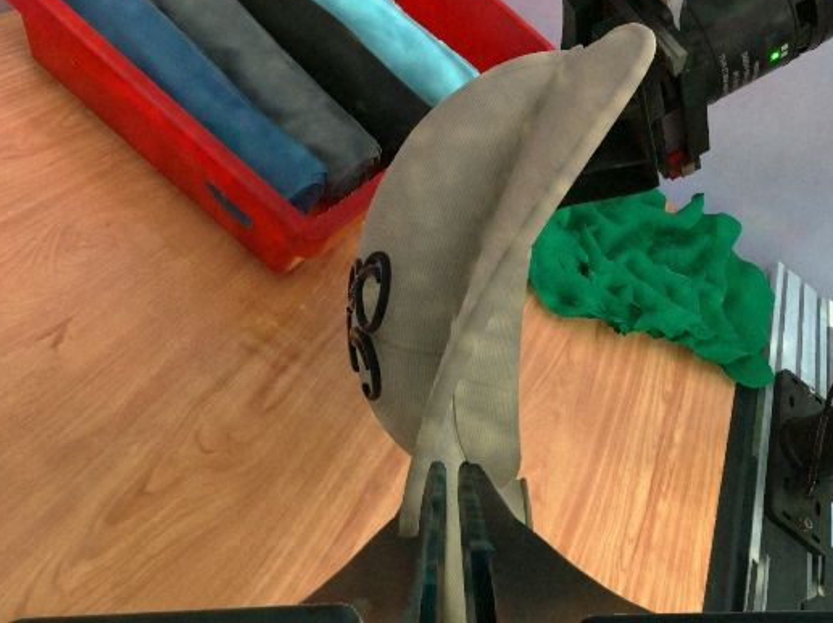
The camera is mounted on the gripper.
What's the approach distance from the fingertips to the red box located at column 102, row 71 in cm? Round it. Leave out the unit.
30
Does the end effector need a leftward or rightward shift to align with the red box located at column 102, row 71?
left
